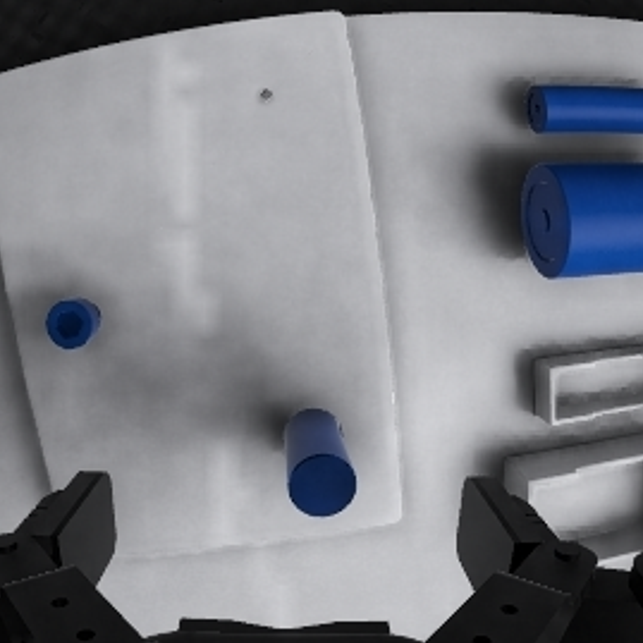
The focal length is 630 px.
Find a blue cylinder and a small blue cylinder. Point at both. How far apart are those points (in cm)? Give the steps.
Blue cylinder: pixel (326, 472), depth ≈ 14.3 cm
Small blue cylinder: pixel (68, 319), depth ≈ 15.8 cm
Gap in the image plane ≈ 7.7 cm
Depth gap = 15.8 - 14.3 = 1.5 cm
Total distance = √(gap in the image plane² + depth gap²) = √(7.7² + 1.5²) = 7.8 cm
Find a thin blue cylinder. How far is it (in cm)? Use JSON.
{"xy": [603, 101], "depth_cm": 15.0}
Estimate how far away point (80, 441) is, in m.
0.179
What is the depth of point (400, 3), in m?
0.162
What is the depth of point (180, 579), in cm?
20.7
